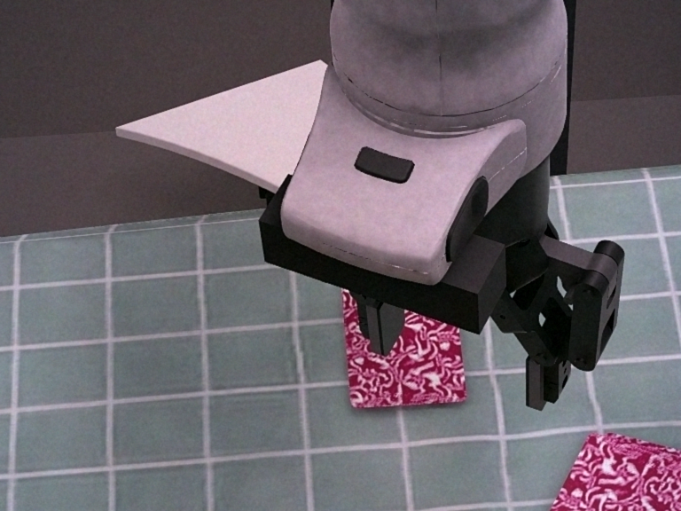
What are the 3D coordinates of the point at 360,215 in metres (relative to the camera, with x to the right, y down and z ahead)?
(0.007, -0.015, 0.852)

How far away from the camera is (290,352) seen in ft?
3.834

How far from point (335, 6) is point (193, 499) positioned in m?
0.331

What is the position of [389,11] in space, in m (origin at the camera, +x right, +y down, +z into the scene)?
(0.017, -0.084, 0.815)

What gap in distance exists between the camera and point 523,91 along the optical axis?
2.797 ft

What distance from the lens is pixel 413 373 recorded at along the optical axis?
3.790 ft

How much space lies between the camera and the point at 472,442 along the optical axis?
113.2 cm

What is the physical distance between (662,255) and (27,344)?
323 millimetres

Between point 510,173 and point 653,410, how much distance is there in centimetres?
29.8

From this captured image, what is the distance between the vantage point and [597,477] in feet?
3.644

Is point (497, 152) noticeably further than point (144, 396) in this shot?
No

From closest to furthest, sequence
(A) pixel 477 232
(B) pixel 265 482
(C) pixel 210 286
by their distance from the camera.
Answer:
(A) pixel 477 232, (B) pixel 265 482, (C) pixel 210 286

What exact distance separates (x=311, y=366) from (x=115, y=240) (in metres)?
0.132

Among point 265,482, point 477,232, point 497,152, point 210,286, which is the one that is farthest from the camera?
point 210,286

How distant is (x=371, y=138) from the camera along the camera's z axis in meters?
0.864

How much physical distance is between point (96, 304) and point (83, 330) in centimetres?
1.7

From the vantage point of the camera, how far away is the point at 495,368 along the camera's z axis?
1157 millimetres

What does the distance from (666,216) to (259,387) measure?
0.758 ft

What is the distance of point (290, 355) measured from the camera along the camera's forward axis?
45.97 inches

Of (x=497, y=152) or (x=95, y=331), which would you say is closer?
(x=497, y=152)

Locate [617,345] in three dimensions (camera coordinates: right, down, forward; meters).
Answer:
(0.137, 0.044, 1.164)

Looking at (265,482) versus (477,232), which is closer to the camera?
(477,232)

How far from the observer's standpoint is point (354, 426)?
3.741 ft
